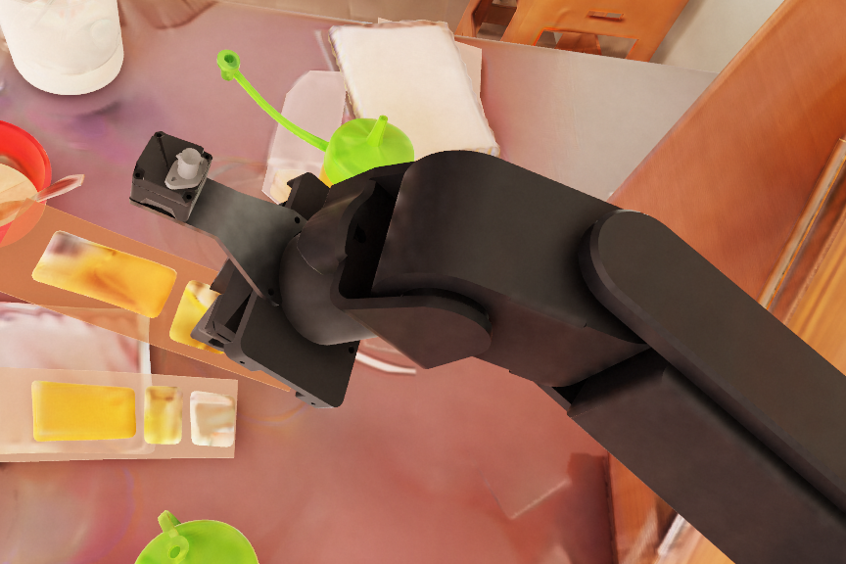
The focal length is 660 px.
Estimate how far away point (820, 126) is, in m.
0.36
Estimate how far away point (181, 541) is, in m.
0.31
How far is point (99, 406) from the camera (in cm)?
42.5
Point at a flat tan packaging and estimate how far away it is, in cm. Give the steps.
Position in the image: (134, 273)
Edge pixels: (133, 338), (165, 251)
Span in the image = √((165 - 133)² + (338 - 251)²) = 93 px
True span ≈ 5.8 cm
Distance from the camera = focal length · true span / span in the image = 660 · 5.8 / 93 = 41.2 cm
